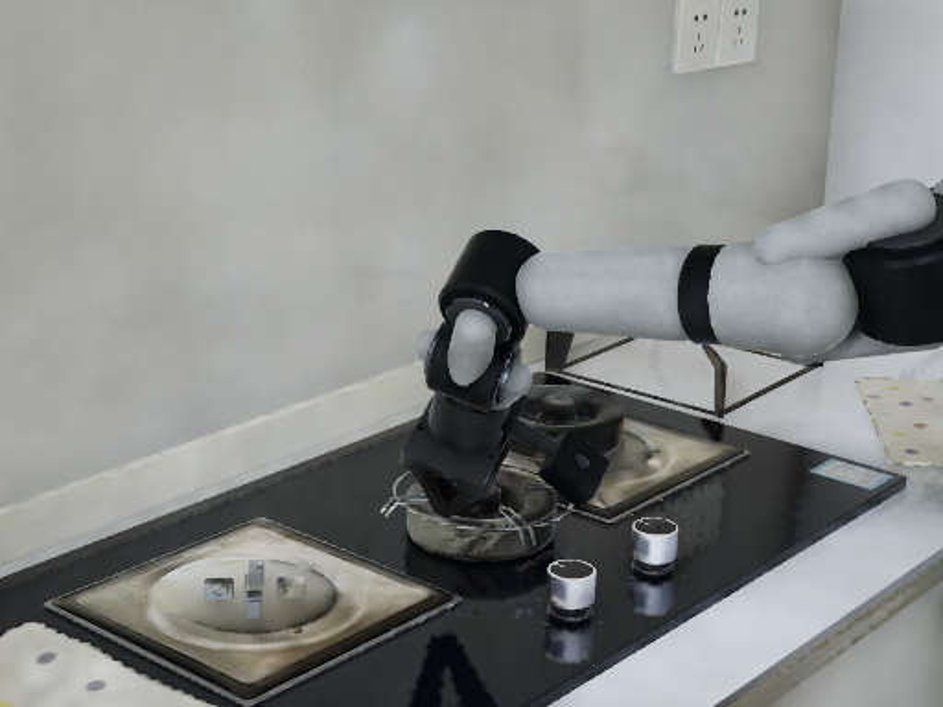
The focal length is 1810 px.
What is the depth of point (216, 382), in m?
1.622
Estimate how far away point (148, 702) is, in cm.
122.8
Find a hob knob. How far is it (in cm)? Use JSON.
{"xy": [645, 531], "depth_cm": 144.8}
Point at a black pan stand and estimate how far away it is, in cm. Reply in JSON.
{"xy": [553, 352], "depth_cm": 195.1}
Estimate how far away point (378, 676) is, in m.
1.282
